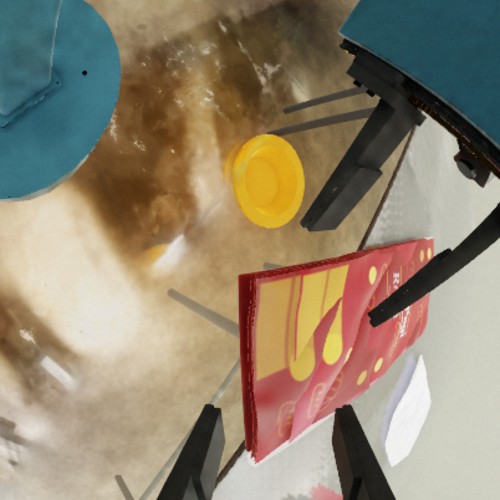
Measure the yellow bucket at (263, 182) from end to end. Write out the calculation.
True span ≈ 39.4 cm
Endpoints: (268, 134), (268, 227)
Span in the image = 227 − 134 = 93 px
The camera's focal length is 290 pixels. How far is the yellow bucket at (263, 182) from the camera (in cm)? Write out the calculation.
Distance = focal length × true span / span in the image = 290 × 39.4 / 93 = 122.9 cm
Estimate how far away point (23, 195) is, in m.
0.455
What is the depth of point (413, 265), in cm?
24.7
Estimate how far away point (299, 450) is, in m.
0.161
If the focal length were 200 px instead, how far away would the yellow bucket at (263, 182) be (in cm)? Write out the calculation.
Distance = focal length × true span / span in the image = 200 × 39.4 / 93 = 84.7 cm
